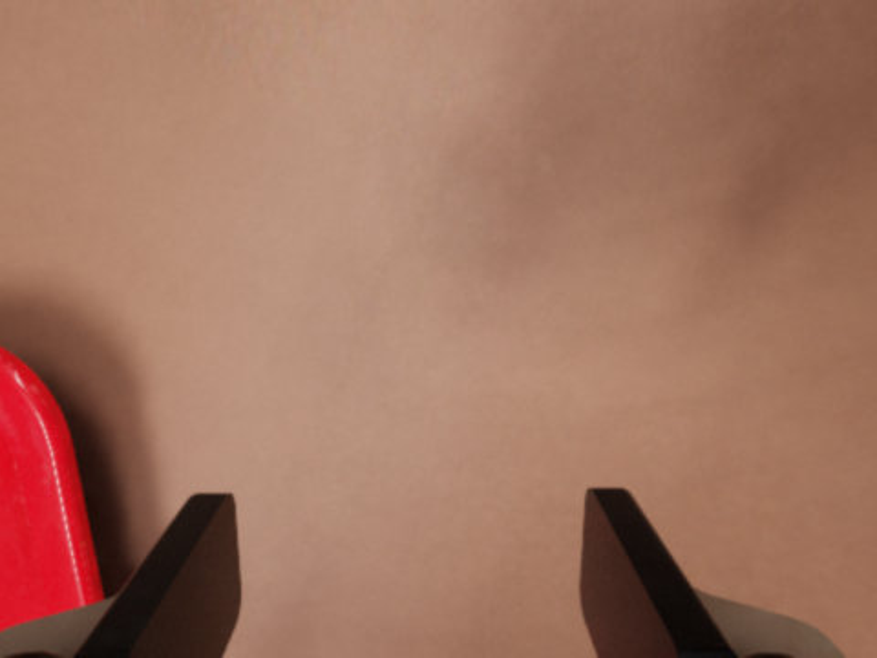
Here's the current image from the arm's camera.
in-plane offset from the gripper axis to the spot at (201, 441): Left 7 cm and down 3 cm.
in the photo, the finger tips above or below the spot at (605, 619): Above.
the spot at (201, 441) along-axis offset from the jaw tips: 11 cm.
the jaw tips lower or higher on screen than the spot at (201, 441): Lower.
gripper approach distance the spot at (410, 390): 10 cm.
